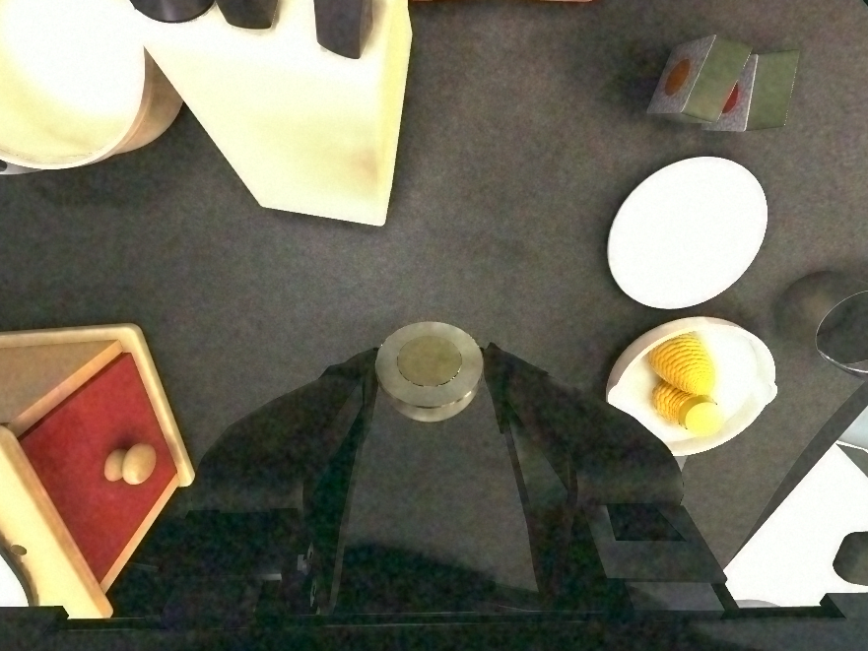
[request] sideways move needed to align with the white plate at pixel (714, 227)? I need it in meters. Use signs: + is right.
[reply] 0.191
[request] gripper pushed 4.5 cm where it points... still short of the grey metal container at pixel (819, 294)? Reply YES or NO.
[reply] YES
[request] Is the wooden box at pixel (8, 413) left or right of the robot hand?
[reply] left
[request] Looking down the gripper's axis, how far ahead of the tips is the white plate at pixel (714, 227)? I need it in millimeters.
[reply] 132
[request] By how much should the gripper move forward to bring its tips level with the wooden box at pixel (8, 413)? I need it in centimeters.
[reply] 3.4
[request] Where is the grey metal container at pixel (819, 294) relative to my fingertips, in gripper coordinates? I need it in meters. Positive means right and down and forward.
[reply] 0.259, 0.037, 0.111
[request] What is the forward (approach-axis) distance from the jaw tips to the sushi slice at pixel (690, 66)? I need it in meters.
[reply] 0.117
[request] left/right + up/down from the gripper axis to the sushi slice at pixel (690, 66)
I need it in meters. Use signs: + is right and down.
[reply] 0.137, -0.097
